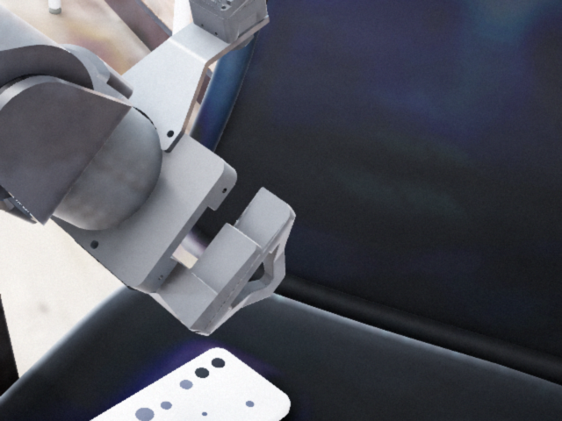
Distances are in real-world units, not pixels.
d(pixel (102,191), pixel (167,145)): 3.8 cm.
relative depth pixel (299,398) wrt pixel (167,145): 27.4 cm.
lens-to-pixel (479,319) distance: 71.1 cm.
